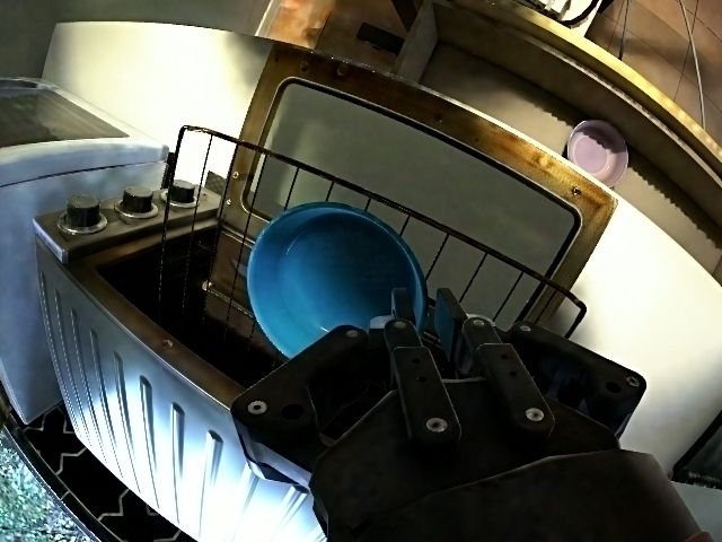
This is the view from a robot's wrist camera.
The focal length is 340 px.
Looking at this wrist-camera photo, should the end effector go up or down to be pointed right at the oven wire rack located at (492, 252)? up
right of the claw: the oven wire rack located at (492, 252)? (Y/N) Y.
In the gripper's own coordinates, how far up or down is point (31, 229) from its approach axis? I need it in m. 0.038 up
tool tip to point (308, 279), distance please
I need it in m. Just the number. 0.094
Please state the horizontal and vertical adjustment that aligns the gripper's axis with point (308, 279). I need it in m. 0.067 left / 0.010 down
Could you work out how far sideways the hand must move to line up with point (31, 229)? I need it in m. 0.378 left
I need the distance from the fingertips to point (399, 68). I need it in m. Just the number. 0.343
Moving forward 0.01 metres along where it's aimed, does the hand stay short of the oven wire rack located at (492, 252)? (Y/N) Y.
